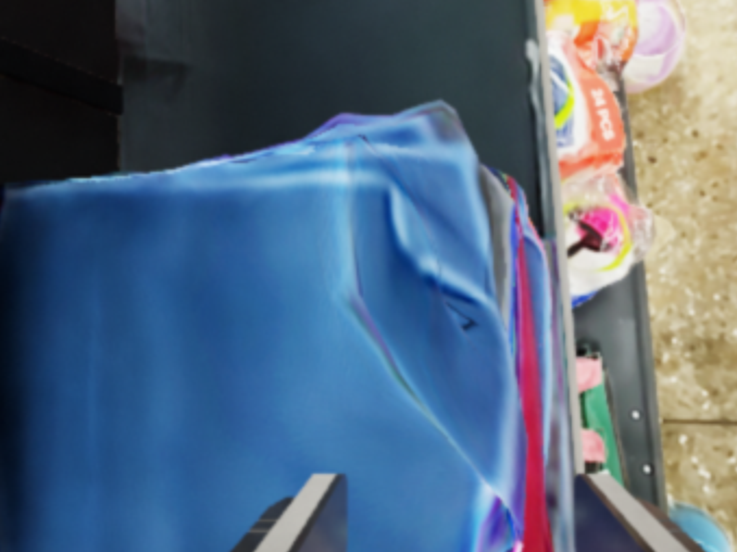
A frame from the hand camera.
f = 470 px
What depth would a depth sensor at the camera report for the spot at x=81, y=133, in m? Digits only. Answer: 0.472
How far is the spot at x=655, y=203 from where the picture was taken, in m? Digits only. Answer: 0.675
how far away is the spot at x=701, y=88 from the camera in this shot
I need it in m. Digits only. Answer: 0.646
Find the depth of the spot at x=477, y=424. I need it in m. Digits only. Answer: 0.126
